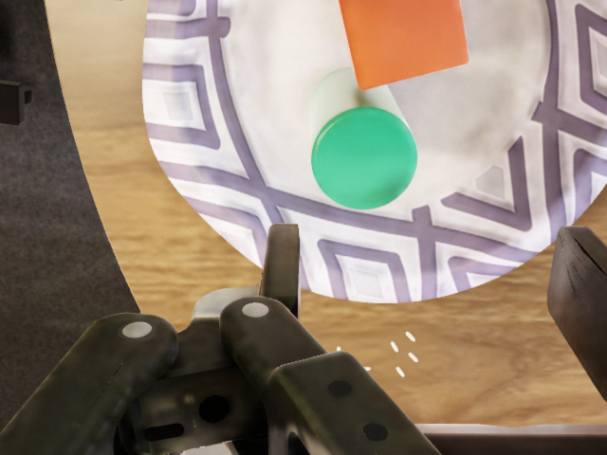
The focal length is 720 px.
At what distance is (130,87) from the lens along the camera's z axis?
250mm

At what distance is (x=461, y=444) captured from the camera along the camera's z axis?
92 millimetres

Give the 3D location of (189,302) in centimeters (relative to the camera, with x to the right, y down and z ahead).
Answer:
(-4.5, 2.9, 28.3)

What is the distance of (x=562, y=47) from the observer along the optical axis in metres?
0.23

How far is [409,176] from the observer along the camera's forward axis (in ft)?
0.64

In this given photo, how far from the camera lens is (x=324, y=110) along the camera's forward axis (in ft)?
0.67

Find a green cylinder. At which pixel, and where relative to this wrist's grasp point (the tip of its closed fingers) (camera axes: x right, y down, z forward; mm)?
[370,132], offset (-10, -32, 23)

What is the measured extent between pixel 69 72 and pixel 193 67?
57mm

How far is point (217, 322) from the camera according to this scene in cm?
12.5

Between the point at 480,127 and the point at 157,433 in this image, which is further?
the point at 480,127

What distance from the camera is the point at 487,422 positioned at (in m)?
0.31

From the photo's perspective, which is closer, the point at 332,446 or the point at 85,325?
the point at 332,446

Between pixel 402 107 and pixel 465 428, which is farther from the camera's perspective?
pixel 402 107

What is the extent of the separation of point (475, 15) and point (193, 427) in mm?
178

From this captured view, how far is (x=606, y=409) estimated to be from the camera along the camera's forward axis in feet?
1.00

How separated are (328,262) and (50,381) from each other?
0.474 feet

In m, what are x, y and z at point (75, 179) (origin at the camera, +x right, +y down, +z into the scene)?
(-0.439, -0.092, 1.400)
